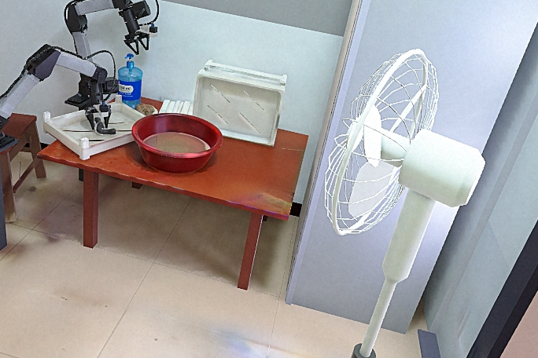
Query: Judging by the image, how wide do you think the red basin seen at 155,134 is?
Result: 0.33 m
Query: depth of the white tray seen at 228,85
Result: 2.15 m
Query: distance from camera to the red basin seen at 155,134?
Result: 2.06 m
